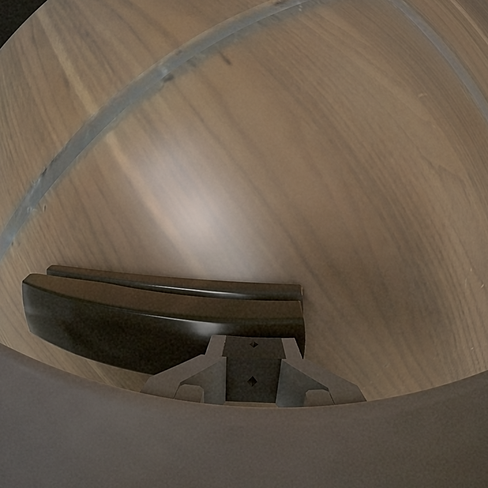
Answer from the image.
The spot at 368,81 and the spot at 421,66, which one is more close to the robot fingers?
spot at 368,81
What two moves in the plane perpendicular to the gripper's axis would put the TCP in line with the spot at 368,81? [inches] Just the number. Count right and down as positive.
2.8, -5.3
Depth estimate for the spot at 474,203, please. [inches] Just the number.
4.8
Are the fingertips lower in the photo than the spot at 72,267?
yes
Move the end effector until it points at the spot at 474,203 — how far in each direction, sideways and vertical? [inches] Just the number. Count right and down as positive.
6.1, -2.5
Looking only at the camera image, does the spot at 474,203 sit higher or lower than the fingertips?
higher
